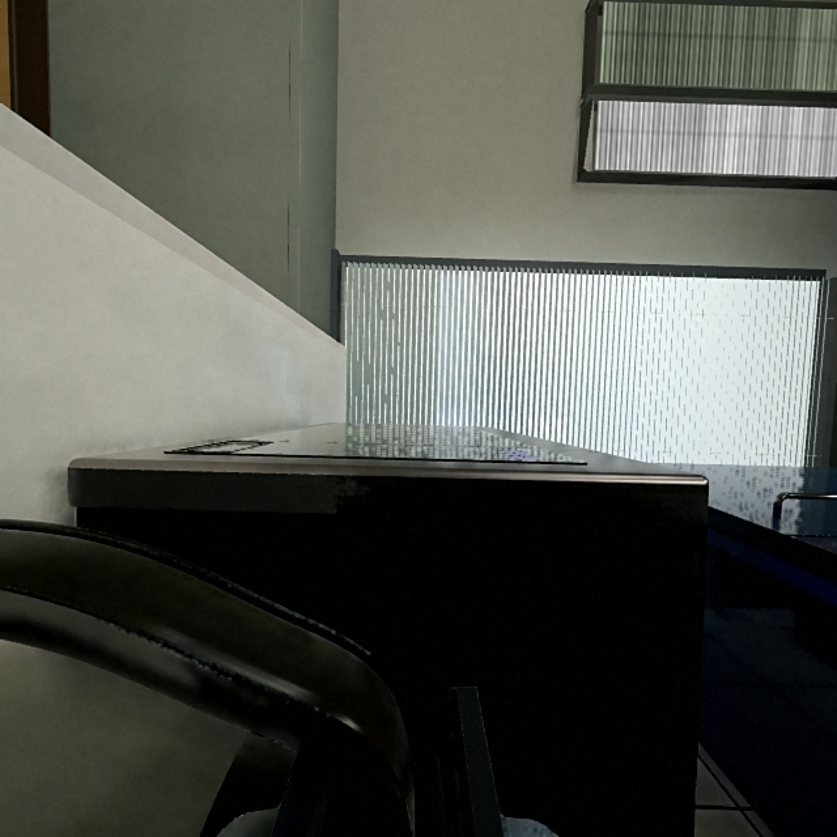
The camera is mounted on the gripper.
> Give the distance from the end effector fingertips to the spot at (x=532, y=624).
The spot at (x=532, y=624) is located 9.9 centimeters from the end effector's fingertips.
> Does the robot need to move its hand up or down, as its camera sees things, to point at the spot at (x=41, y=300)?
Judging by the wrist camera, the tool tip reaches alignment with the spot at (x=41, y=300) by moving up.
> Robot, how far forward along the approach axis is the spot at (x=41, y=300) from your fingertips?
The approach depth from the fingertips to the spot at (x=41, y=300) is about 10.3 centimeters.
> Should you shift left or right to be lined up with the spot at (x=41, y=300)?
To grasp the spot at (x=41, y=300), the jaws have to slide left.
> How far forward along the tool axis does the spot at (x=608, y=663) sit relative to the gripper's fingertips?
The approach-axis offset between the TCP and the spot at (x=608, y=663) is 7.2 centimeters.
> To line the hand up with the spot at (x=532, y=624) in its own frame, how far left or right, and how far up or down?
Aligning the claw with the spot at (x=532, y=624) in the tool frame takes 6.0 centimeters right and 2.9 centimeters down.
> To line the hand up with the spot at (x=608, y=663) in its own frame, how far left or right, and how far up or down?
To line the gripper up with the spot at (x=608, y=663) in its own frame, it should move 9.7 centimeters right and 4.9 centimeters down.
